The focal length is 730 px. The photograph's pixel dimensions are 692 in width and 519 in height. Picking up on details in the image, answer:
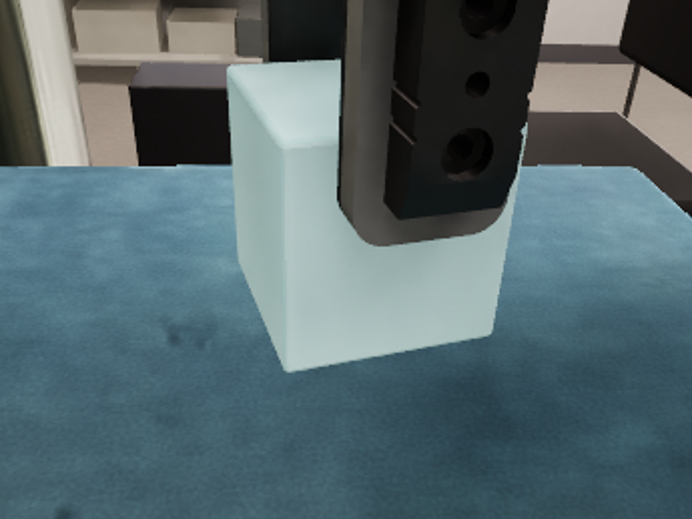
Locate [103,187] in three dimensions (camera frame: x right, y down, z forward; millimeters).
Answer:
(-148, -43, 451)

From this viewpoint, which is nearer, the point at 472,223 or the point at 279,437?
the point at 472,223

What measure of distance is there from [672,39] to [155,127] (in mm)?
1080

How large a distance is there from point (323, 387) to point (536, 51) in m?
0.23

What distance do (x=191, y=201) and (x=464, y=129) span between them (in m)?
0.37

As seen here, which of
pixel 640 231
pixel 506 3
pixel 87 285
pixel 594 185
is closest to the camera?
pixel 506 3

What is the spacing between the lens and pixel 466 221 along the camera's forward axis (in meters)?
0.10

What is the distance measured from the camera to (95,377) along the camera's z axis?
292mm

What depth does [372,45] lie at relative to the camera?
0.08 metres

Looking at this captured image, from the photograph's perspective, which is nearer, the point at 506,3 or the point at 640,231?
the point at 506,3

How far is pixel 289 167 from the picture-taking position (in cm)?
9.2

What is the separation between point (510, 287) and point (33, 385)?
0.734 feet

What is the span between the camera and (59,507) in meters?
0.23

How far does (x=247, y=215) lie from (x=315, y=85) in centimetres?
2.4

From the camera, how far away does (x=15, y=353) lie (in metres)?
0.30

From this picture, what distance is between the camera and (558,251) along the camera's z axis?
39.9cm

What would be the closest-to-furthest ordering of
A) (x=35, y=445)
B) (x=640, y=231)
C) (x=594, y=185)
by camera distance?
(x=35, y=445), (x=640, y=231), (x=594, y=185)

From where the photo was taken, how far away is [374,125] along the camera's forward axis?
0.282 feet

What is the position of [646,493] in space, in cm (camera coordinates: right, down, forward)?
(10.5, 8.2, 24.6)

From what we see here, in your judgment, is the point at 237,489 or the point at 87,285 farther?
the point at 87,285

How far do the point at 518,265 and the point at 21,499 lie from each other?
0.850 feet

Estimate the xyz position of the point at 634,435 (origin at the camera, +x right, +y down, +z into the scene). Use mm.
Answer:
(111, 68, 272)

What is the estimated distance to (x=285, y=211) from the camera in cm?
9.5
